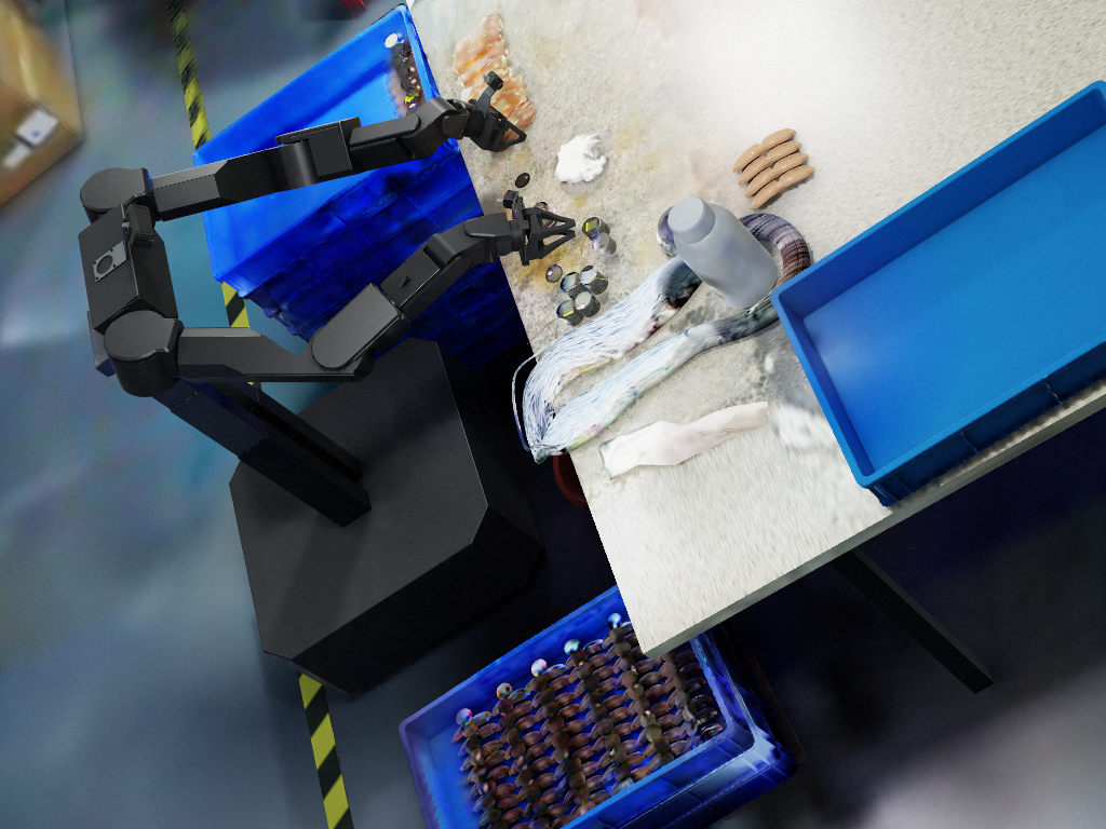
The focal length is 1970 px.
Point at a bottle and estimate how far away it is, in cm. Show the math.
Position in the image: (747, 259)
Edge pixels: (696, 274), (744, 226)
Size in pixels = √((744 − 696)² + (274 − 226)²) = 68 px
True size ≈ 11.0 cm
Distance from the camera = focal length × true size ÷ size in pixels = 1970 × 11.0 ÷ 68 = 318.7 cm
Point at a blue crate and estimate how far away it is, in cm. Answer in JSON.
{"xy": [1017, 339], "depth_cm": 297.5}
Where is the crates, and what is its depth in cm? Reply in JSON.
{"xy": [769, 758], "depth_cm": 360.4}
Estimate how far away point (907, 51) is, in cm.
337.4
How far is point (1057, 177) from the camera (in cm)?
307.0
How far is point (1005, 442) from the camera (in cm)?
291.6
